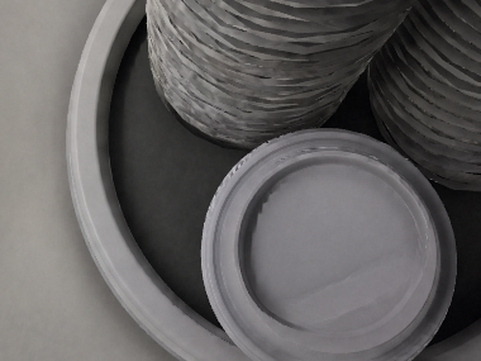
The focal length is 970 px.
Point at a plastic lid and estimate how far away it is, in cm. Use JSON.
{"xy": [385, 275], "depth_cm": 33.5}
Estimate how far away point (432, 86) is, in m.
0.34
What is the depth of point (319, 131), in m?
0.36
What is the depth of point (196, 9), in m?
0.28
